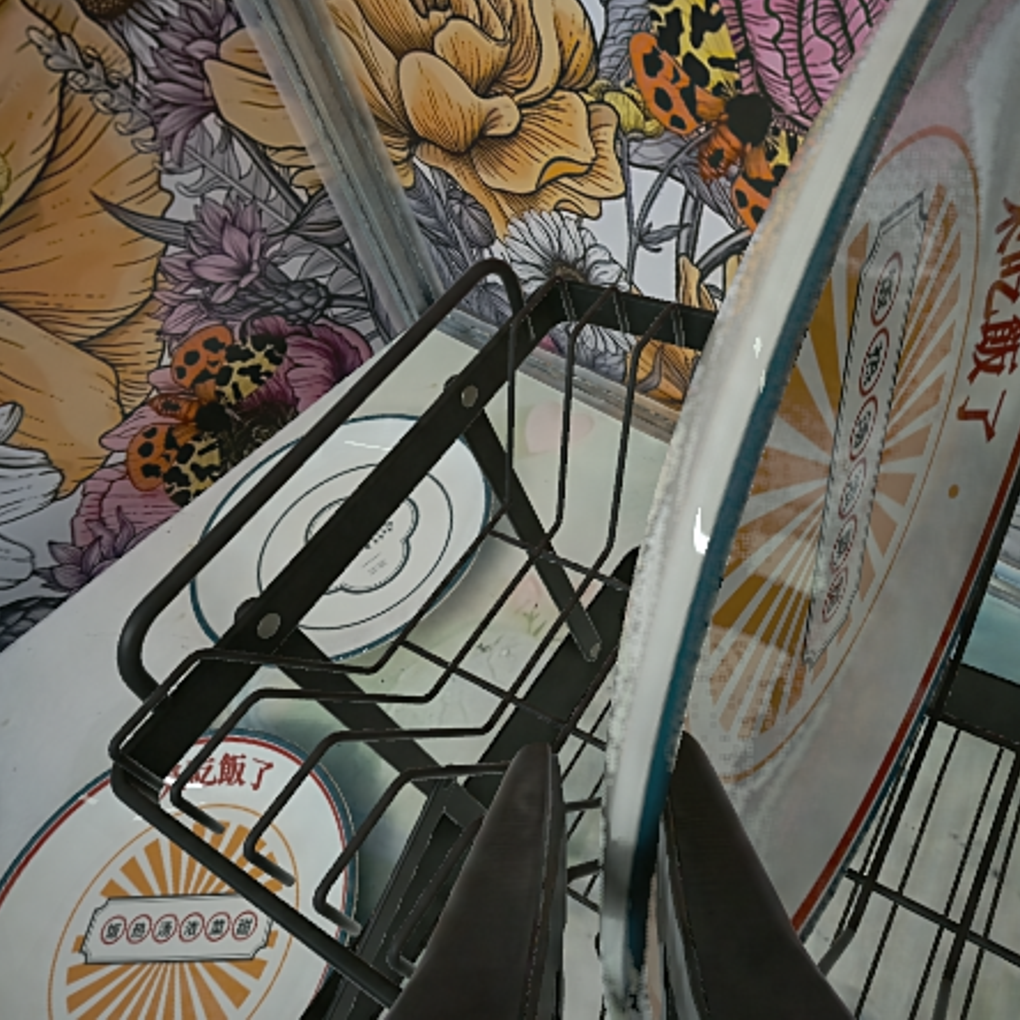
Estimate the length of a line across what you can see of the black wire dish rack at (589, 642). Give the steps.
Real size ≈ 20.8 cm
Edge pixels: (209, 871), (684, 305)
Size in pixels = sqrt((684 - 209)^2 + (871 - 305)^2) = 739 px
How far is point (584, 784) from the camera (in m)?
0.450
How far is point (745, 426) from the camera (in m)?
0.072
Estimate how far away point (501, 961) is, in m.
0.067
